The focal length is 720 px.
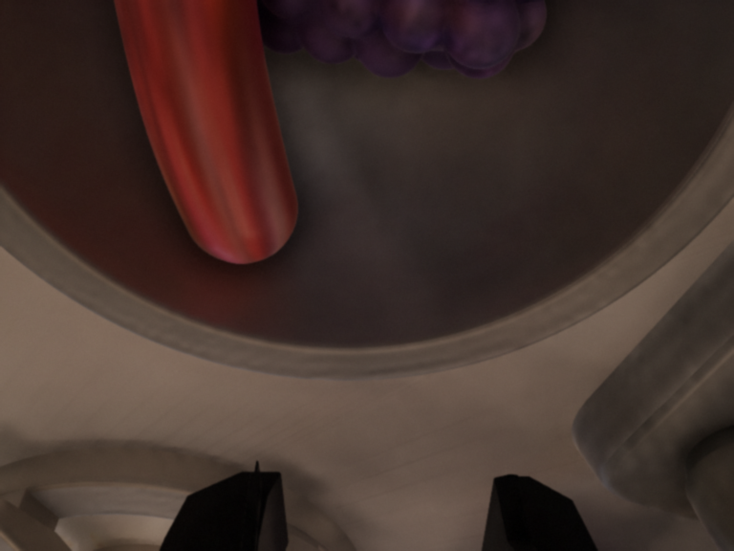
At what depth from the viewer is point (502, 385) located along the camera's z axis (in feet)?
0.57

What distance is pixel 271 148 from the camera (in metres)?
0.15

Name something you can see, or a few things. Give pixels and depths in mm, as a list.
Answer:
- toy hot dog (232, 159): 142 mm

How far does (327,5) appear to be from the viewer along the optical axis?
14.0cm

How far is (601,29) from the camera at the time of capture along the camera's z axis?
0.507ft

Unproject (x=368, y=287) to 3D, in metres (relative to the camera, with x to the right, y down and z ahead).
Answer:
(0.000, 0.003, 0.174)

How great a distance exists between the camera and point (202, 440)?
7.26 inches

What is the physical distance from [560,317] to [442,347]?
2.7 cm

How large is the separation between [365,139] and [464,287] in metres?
0.05

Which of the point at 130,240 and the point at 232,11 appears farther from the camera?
the point at 130,240

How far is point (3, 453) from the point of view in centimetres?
18.7

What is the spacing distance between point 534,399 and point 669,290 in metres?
0.04

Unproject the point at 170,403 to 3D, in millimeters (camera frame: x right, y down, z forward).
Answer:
(-48, 31, 176)

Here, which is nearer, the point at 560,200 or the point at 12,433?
the point at 560,200

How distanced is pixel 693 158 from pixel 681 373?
4.6cm

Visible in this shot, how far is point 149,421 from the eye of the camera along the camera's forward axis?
180 mm

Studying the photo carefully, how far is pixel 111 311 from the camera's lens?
0.16 metres

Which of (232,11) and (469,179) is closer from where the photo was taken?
(232,11)
